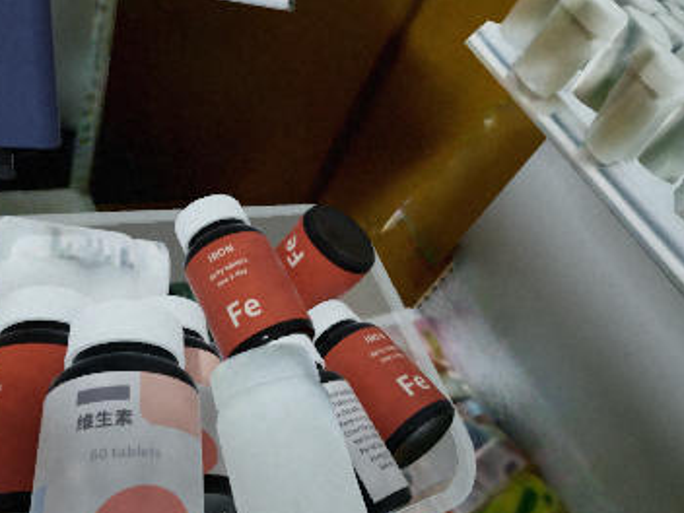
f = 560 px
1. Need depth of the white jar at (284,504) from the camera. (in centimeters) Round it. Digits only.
21
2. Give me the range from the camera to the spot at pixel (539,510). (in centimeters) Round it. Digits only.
75
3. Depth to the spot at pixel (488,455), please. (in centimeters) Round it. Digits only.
74
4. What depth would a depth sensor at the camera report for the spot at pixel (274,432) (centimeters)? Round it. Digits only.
23
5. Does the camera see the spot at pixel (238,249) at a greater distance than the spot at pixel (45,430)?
Yes
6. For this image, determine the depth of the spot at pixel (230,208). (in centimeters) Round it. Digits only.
36
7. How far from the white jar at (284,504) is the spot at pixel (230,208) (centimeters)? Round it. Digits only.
20
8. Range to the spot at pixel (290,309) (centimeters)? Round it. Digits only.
32
